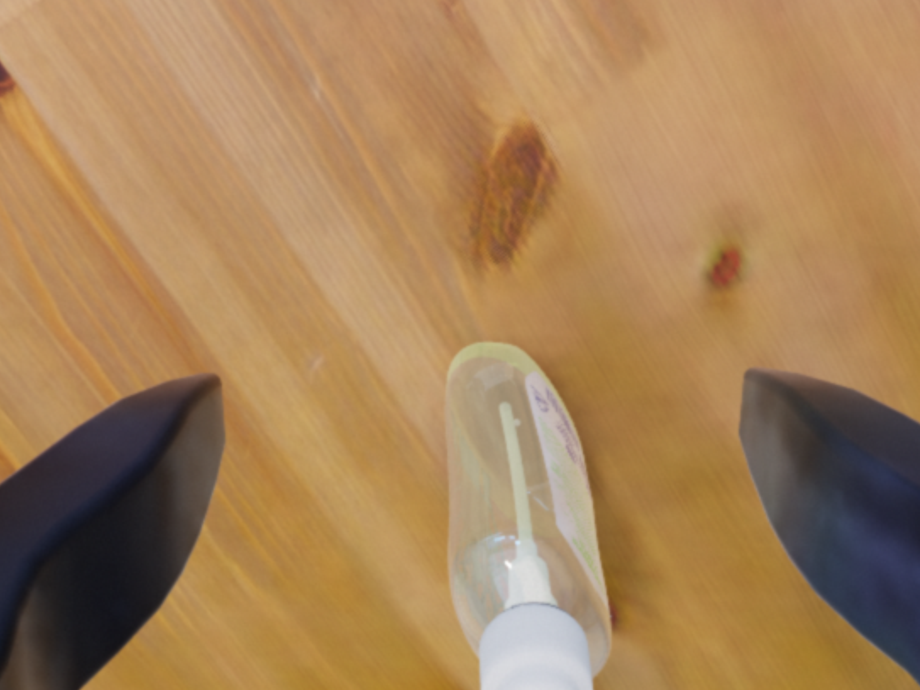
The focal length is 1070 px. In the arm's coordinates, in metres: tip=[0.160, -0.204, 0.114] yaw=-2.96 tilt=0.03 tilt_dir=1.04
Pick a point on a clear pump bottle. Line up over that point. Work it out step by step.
Clear pump bottle: at (532, 472)
Spot straight below the gripper: (477, 148)
Offset right in the image ≈ 0.017 m
Offset up in the image ≈ -0.074 m
Image right, in the arm's axes = (cos(yaw), sin(yaw)) = (cos(-2.96), sin(-2.96)) = (-0.984, -0.181)
Image up, in the arm's axes = (-sin(yaw), cos(yaw)) = (0.181, -0.984)
Move = offset right · image right + offset up · image up = 0.017 · (-0.984, -0.181) + (-0.074) · (0.181, -0.984) = (-0.030, 0.070) m
New position = tip + move = (0.160, -0.204) + (-0.030, 0.070) = (0.130, -0.134) m
Length of the move = √((-0.030)² + 0.070²) = 0.076 m
Lined up already (within 0.02 m)? 0.076 ≥ 0.02, so no
